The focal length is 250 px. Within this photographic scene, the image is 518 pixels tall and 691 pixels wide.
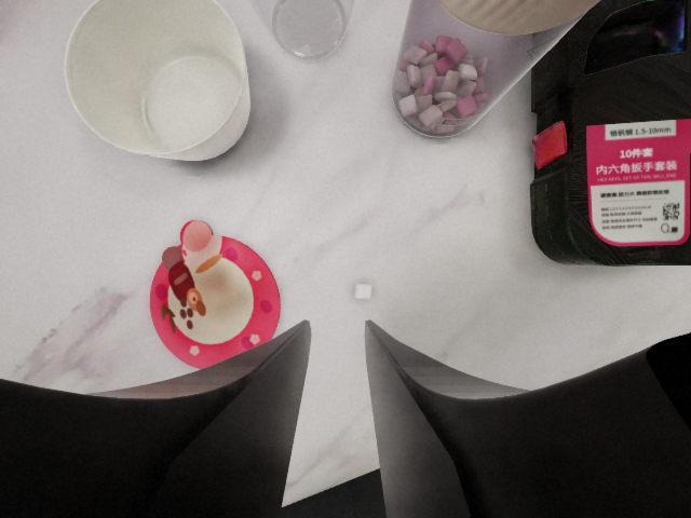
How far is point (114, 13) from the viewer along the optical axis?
0.177m

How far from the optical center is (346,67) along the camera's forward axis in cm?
21.5

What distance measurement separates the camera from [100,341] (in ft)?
0.724

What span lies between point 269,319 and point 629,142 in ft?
0.981

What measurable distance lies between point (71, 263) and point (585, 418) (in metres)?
0.323

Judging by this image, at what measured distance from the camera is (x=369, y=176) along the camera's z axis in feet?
0.712

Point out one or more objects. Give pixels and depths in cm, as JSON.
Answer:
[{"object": "red round coaster", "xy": [199, 316], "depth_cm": 21.7}, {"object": "white bowl", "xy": [191, 109], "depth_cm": 21.4}]

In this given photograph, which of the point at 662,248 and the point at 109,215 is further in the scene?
the point at 109,215

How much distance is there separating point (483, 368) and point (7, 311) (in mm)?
415

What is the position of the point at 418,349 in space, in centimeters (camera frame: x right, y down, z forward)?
(6.3, 7.8, 21.9)

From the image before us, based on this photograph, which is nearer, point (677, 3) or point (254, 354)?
point (254, 354)

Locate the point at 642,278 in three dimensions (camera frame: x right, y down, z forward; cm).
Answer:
(25.4, 1.7, 21.7)

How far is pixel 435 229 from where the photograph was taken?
0.713 ft

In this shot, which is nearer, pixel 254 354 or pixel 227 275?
pixel 254 354

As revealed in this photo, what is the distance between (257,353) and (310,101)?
21.8 cm

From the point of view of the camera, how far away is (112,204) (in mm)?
218

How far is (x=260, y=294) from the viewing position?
0.216m

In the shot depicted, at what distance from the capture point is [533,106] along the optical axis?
0.694 feet
